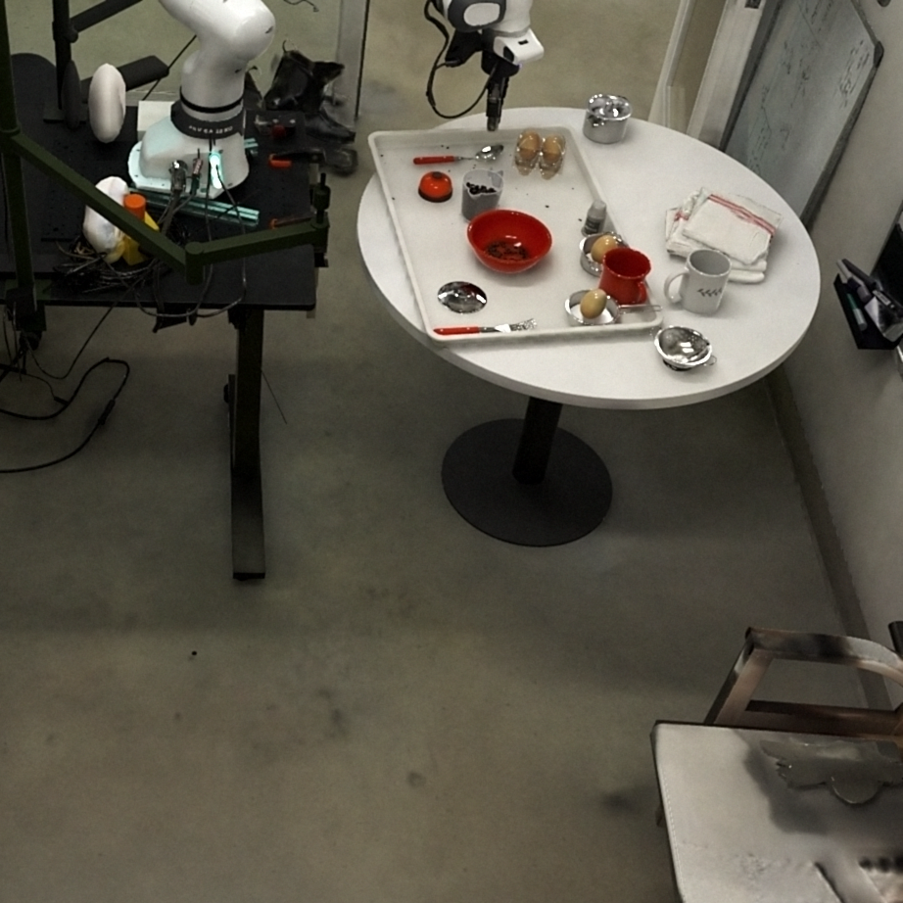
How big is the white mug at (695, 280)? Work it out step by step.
Actual size ≈ 12.1 cm
Opposite edges: (685, 310), (707, 248)
Apparent size = √((707 - 685)² + (310 - 248)²) = 66 px
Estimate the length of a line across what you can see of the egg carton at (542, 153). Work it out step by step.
Actual size ≈ 10.6 cm
Opposite edges: (514, 149), (565, 157)
Apparent size = √((565 - 514)² + (157 - 149)²) = 52 px
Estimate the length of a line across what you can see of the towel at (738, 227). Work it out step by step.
Actual size ≈ 16.3 cm
Opposite edges: (693, 206), (770, 242)
Apparent size = √((770 - 693)² + (242 - 206)²) = 85 px
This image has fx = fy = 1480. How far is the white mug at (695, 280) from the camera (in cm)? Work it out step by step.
Depth = focal length · actual size / apparent size = 1480 · 12.1 / 66 = 271.3 cm
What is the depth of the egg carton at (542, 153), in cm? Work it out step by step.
Depth = focal length · actual size / apparent size = 1480 · 10.6 / 52 = 301.7 cm
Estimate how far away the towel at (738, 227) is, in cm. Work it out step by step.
Depth = focal length · actual size / apparent size = 1480 · 16.3 / 85 = 283.8 cm
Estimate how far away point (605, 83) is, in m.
4.648
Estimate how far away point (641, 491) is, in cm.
347.3
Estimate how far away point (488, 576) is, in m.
3.276
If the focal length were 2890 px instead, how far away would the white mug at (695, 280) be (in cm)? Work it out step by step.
Depth = focal length · actual size / apparent size = 2890 · 12.1 / 66 = 529.8 cm
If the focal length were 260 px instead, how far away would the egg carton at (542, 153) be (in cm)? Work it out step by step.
Depth = focal length · actual size / apparent size = 260 · 10.6 / 52 = 53.0 cm
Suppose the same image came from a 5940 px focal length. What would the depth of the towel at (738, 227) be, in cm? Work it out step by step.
Depth = focal length · actual size / apparent size = 5940 · 16.3 / 85 = 1139.1 cm
